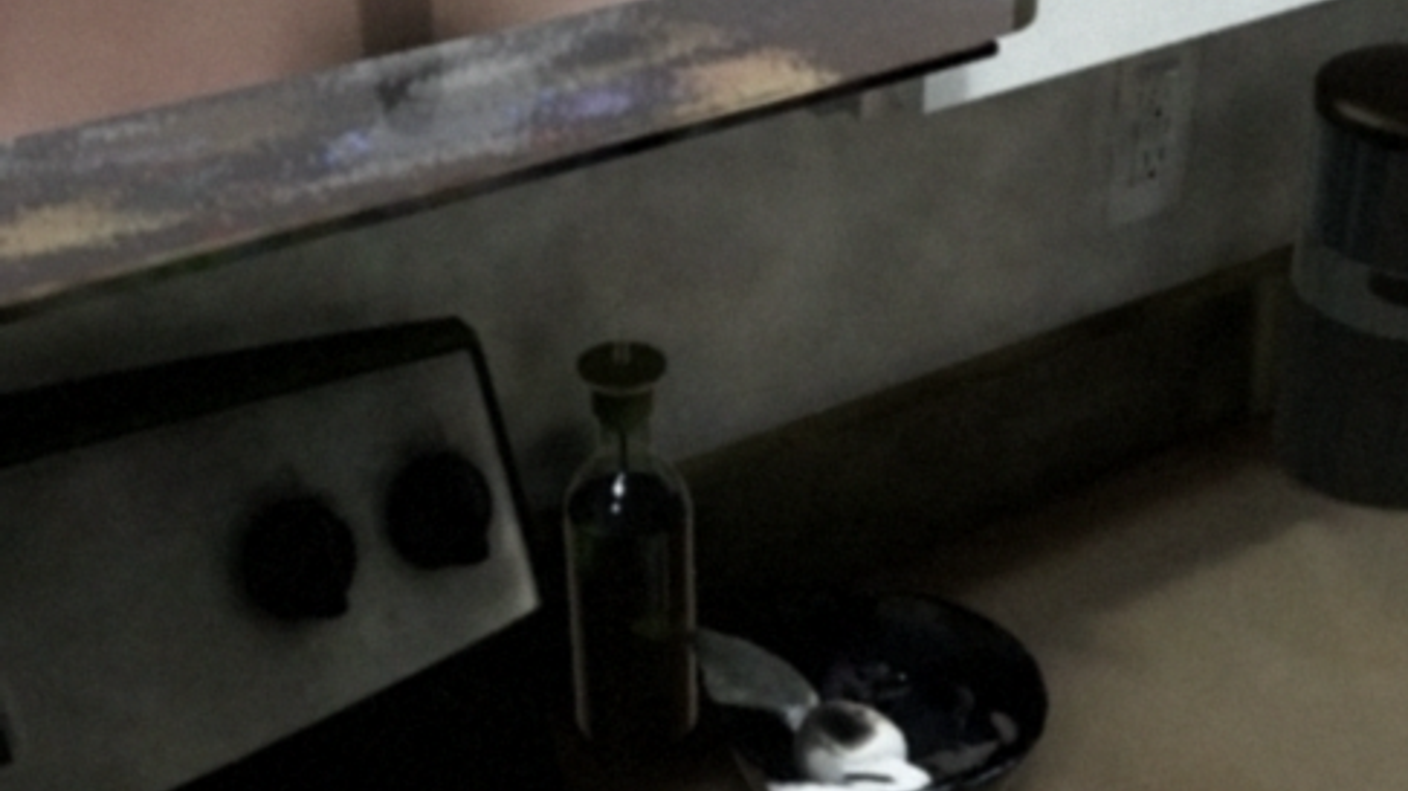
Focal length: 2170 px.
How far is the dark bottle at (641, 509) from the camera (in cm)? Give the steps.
Physical size ≈ 6.3 cm
Edge pixels: (564, 511), (691, 508)
Apparent size = √((691 − 564)² + (511 − 508)²) = 127 px
Distance from the camera = focal length × physical size ÷ apparent size = 2170 × 6.3 ÷ 127 = 107.6 cm
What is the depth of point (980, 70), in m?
0.755
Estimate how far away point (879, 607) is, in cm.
120.1
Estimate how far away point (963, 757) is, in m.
1.127
